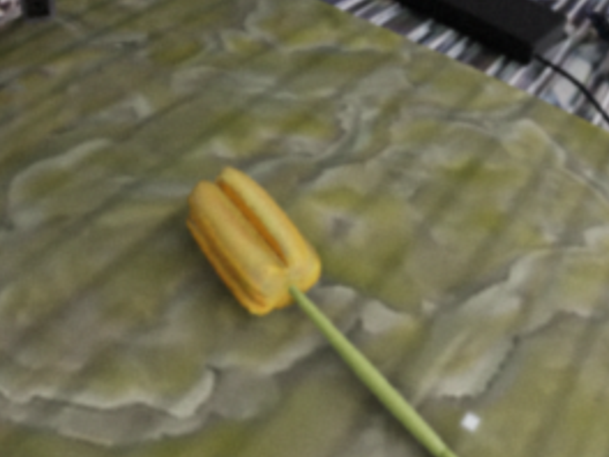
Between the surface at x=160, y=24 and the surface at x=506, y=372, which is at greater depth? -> The surface at x=160, y=24.
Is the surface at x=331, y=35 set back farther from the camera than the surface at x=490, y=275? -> Yes.
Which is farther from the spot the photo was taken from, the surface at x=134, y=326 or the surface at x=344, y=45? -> The surface at x=344, y=45.
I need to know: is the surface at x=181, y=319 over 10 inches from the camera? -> Yes.
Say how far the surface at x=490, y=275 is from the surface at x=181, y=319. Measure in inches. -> 7.2 inches.
